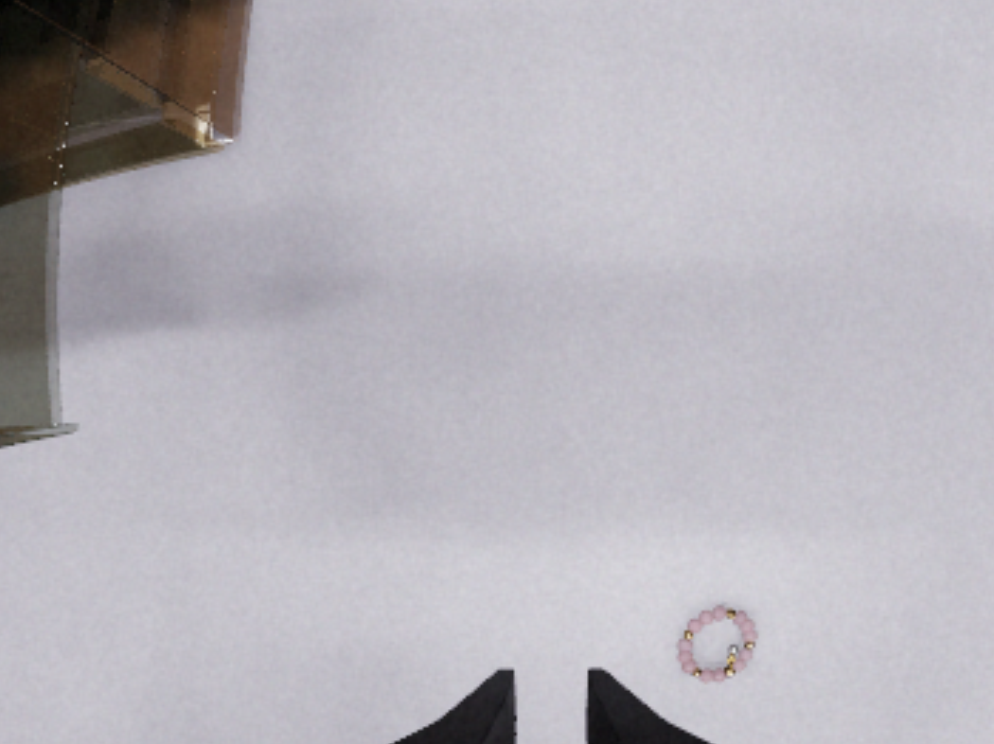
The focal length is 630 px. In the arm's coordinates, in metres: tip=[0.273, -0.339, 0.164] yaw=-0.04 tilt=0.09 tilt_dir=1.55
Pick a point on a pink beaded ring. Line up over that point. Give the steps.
Pink beaded ring: pixel (688, 665)
Spot straight below the gripper: (551, 561)
Offset right in the picture ≈ 0.042 m
Offset up in the picture ≈ -0.034 m
Picture right, in the arm's axes = (cos(yaw), sin(yaw)) = (cos(-0.04), sin(-0.04)) = (0.999, -0.040)
Picture up, in the arm's axes = (-sin(yaw), cos(yaw)) = (0.040, 0.999)
Move = offset right × picture right + offset up × picture up = 0.042 × (0.999, -0.040) + (-0.034) × (0.040, 0.999) = (0.041, -0.036) m
Goal = tip + move = (0.273, -0.339) + (0.041, -0.036) = (0.314, -0.375) m
Length of the move = √(0.041² + (-0.036)²) = 0.055 m
Lined up before the move (within 0.02 m)? 0.055 ≥ 0.02, so no
